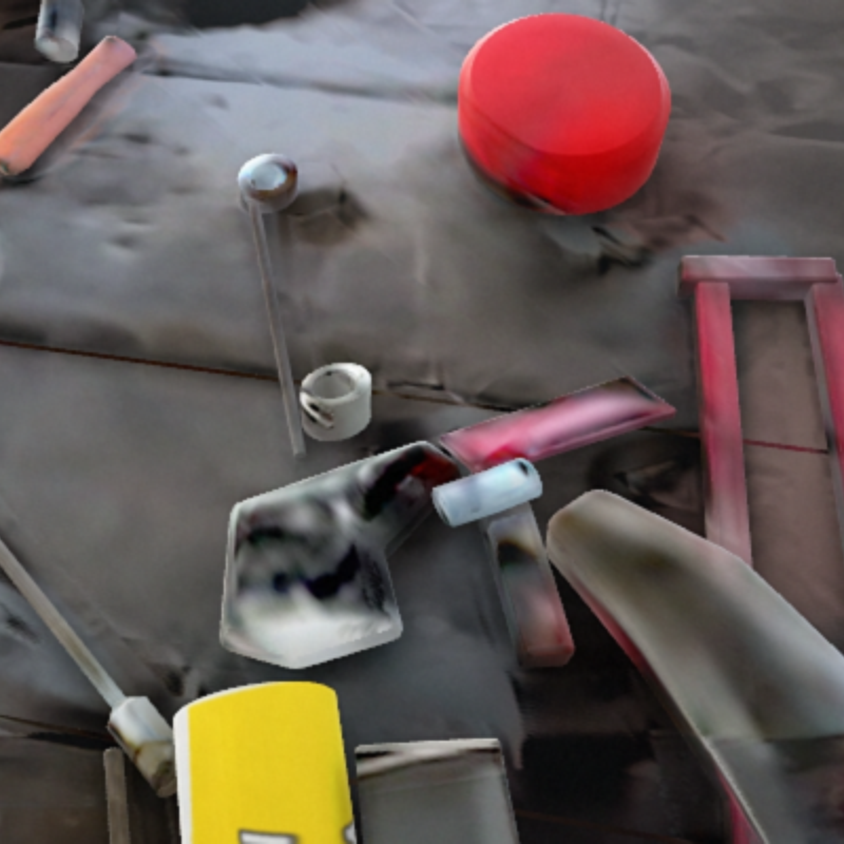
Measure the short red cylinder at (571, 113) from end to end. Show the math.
Actual span ≈ 9.3 cm
Edge pixels: (457, 113), (668, 113)
Span in the image = 668 − 457 = 211 px
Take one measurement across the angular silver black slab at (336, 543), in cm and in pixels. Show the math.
Actual span ≈ 6.8 cm
Edge pixels: (314, 477), (370, 647)
Span in the image = √((370 − 314)² + (647 − 477)²) = 179 px
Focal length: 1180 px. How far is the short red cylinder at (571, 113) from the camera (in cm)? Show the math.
Depth = focal length × actual span / span in the image = 1180 × 9.3 / 211 = 52.0 cm
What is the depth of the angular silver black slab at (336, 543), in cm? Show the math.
Depth = focal length × actual span / span in the image = 1180 × 6.8 / 179 = 44.8 cm
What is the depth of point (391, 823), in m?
0.365
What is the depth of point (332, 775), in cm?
37.7
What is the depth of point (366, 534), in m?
0.438
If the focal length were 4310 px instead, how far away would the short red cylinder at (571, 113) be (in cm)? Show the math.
Depth = focal length × actual span / span in the image = 4310 × 9.3 / 211 = 190.0 cm
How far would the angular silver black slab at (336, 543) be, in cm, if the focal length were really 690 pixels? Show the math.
Depth = focal length × actual span / span in the image = 690 × 6.8 / 179 = 26.2 cm
